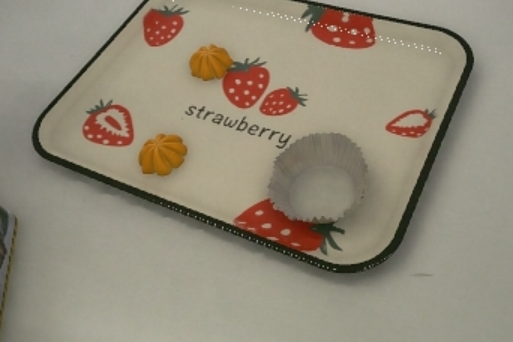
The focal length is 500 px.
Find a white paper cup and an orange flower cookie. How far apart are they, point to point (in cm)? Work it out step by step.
White paper cup: pixel (290, 179), depth ≈ 41.0 cm
Orange flower cookie: pixel (155, 159), depth ≈ 42.9 cm
Offset across the image ≈ 11.8 cm
Depth offset = 42.9 - 41.0 = 1.9 cm
Distance = √(offset across the image² + depth offset²) = √(11.8² + 1.9²) = 12.0 cm
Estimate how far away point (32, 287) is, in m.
0.398
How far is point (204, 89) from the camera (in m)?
0.487
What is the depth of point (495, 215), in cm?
38.3
